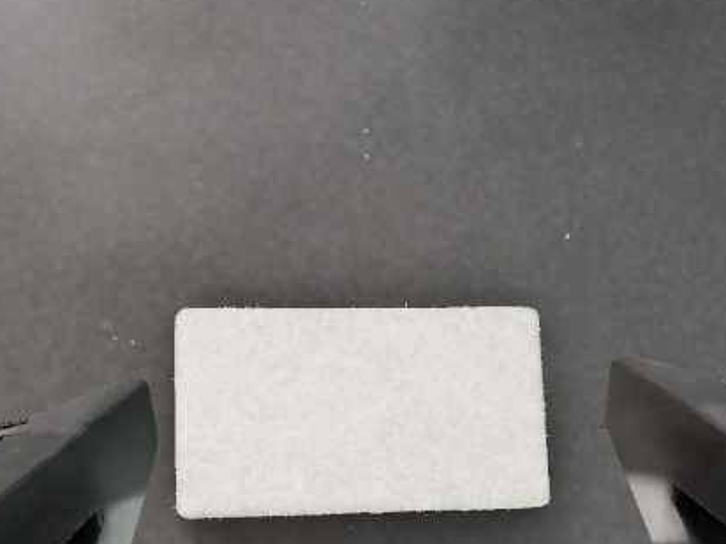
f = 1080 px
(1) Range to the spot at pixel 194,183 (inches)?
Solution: The spot at pixel 194,183 sits about 13.2 in away.
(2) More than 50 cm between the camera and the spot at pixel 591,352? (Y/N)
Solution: N
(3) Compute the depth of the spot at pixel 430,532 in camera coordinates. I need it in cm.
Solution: Roughly 32.6 cm from the viewpoint.
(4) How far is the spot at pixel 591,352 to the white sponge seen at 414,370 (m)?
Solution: I'd say 0.074 m.
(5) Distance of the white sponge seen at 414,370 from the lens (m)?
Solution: It's roughly 0.306 m from the lens.
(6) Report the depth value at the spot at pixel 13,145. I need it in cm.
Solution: 32.9 cm.
